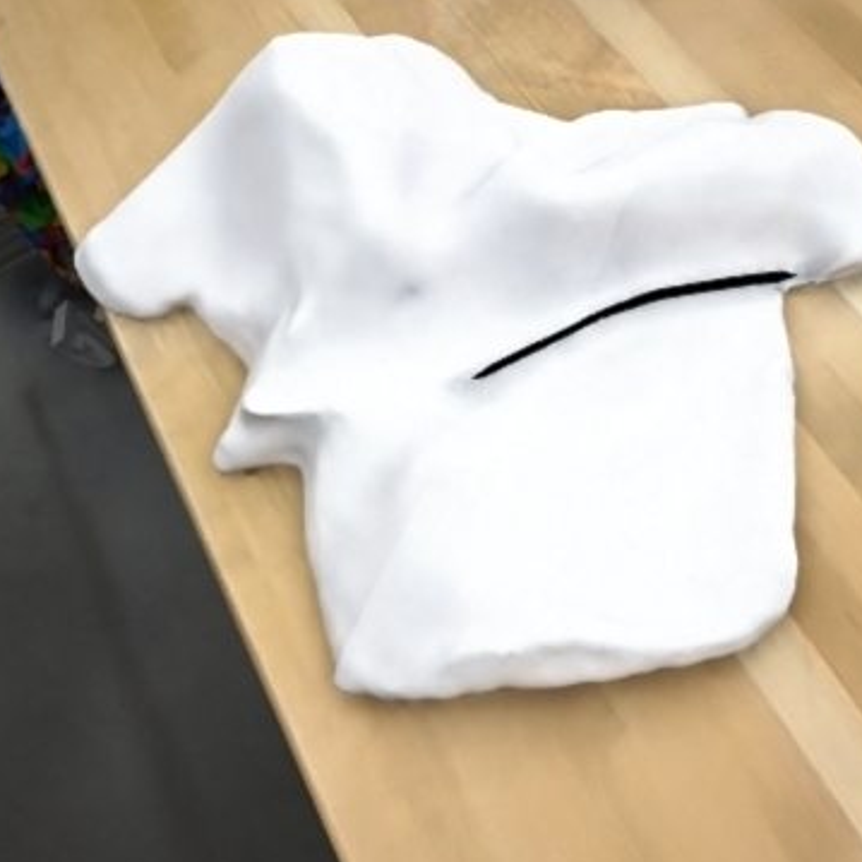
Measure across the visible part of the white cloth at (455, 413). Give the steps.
Physical span: about 27.0 cm
Endpoints: (401, 698), (514, 108)
Span in pixels = sqrt((514 - 401)^2 + (698 - 108)^2) = 601 px
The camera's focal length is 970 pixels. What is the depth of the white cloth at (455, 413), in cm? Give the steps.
Depth = focal length * physical span / span in pixels = 970 * 27.0 / 601 = 43.6 cm
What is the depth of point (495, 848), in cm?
37.4
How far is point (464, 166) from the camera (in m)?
0.438
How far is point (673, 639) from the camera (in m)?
0.362
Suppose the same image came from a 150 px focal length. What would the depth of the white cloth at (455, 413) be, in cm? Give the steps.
Depth = focal length * physical span / span in pixels = 150 * 27.0 / 601 = 6.7 cm
